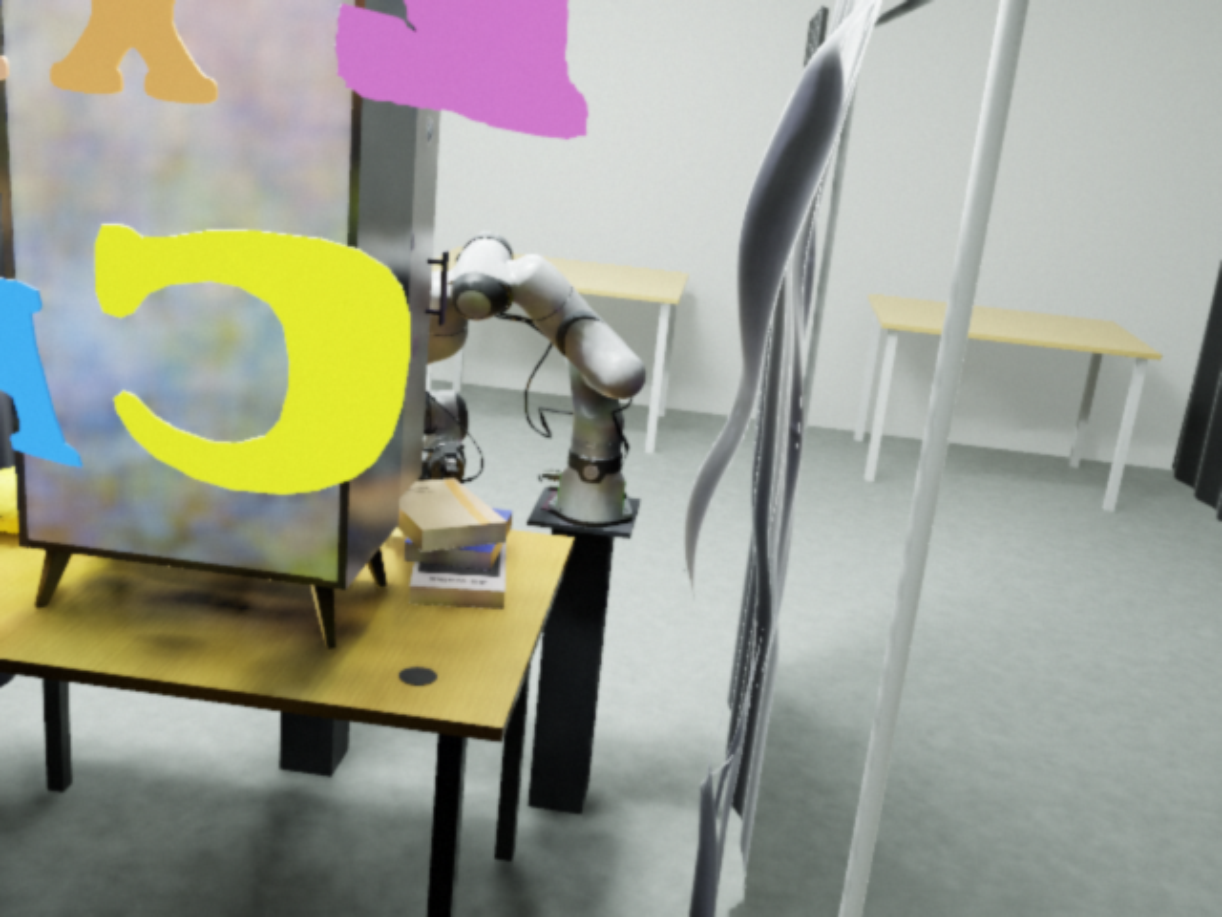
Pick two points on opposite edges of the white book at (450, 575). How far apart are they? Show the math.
Actual size ≈ 17.3 cm
Opposite edges: (412, 575), (505, 575)
Size in pixels = 505 − 412 = 93 px
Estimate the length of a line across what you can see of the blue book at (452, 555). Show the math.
Actual size ≈ 17.3 cm
Opposite edges: (404, 553), (496, 557)
Size in pixels = √((496 − 404)² + (557 − 553)²) = 92 px
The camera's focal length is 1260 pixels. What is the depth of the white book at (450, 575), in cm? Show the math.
Depth = focal length × actual size / size in pixels = 1260 × 17.3 / 93 = 234.4 cm
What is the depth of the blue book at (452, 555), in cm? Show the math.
Depth = focal length × actual size / size in pixels = 1260 × 17.3 / 92 = 236.9 cm
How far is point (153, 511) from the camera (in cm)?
202.8
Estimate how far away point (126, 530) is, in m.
2.04
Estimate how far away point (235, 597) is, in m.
2.23
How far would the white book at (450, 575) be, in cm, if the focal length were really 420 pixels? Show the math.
Depth = focal length × actual size / size in pixels = 420 × 17.3 / 93 = 78.1 cm
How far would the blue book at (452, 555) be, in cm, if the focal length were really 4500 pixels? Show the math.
Depth = focal length × actual size / size in pixels = 4500 × 17.3 / 92 = 846.2 cm
